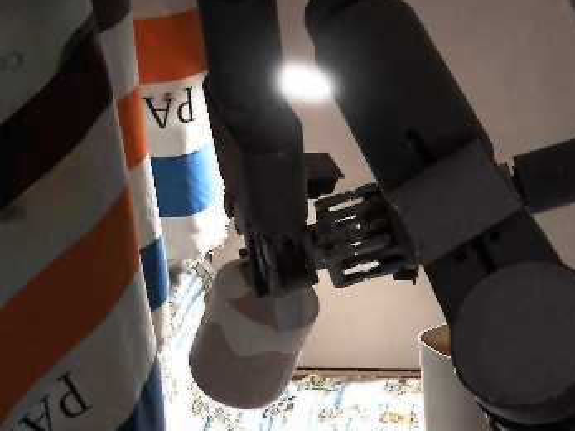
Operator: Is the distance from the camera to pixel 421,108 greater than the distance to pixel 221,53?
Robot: nope
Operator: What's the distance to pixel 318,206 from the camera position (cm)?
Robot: 122.8 cm
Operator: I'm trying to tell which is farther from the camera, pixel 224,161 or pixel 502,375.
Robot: pixel 224,161
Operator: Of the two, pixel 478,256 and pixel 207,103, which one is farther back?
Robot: pixel 207,103
